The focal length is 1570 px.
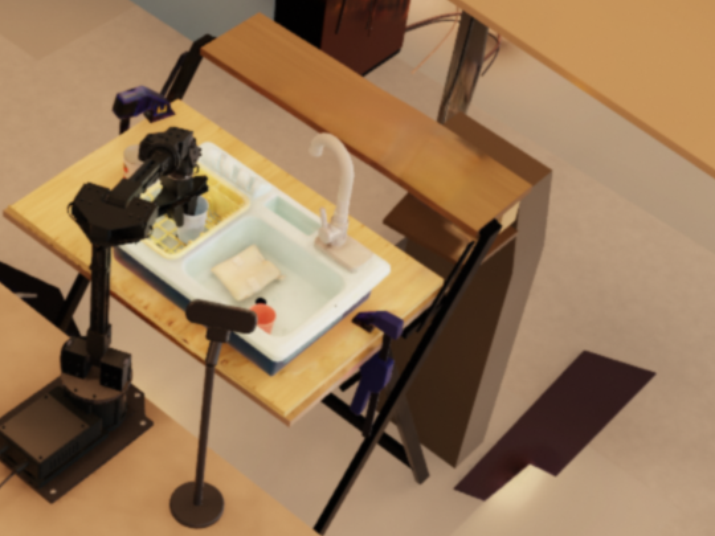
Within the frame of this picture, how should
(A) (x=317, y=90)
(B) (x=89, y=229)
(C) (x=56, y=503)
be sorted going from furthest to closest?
(A) (x=317, y=90), (C) (x=56, y=503), (B) (x=89, y=229)

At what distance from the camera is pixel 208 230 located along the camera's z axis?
2.380m

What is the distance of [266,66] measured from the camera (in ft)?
8.801

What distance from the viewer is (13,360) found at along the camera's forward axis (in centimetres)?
231.2

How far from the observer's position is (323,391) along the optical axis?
2325mm

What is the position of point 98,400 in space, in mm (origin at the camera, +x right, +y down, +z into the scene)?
(-359, 184, 2170)

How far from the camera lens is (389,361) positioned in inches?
95.72

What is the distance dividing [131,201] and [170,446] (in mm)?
409

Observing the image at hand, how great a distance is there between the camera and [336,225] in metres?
2.362

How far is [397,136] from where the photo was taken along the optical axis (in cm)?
260.1

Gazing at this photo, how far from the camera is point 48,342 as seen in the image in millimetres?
2345

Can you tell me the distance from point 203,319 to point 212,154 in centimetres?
58.3

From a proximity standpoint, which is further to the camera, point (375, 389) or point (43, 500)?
point (375, 389)

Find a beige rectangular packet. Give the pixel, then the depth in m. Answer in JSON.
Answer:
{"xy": [249, 270], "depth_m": 2.399}

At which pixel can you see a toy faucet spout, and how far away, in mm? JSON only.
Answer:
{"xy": [315, 148], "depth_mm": 2332}

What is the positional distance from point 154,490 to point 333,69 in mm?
866

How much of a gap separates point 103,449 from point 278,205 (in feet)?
1.637

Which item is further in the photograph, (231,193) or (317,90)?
(317,90)

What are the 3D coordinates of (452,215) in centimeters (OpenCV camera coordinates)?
(15.0, -8.4, 249.0)
